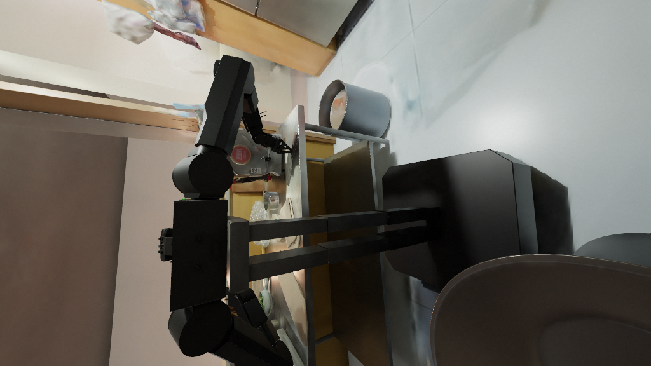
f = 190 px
Depth estimate for point [581, 178], please. 69.7 cm
I'm wondering how far point [636, 101] is from point [581, 178]. 26.8 cm
Could you estimate how far point [365, 11] is from the camera? 172.3 cm
For this image, determine the depth of point [412, 146]. 129.2 cm
distance point [412, 146] and point [365, 11] 140.9 cm
distance point [397, 199] and point [460, 252] 38.2 cm
Estimate how far from the lens point [587, 143] is. 68.8 cm
What distance separates point [460, 252] from the camera? 80.7 cm
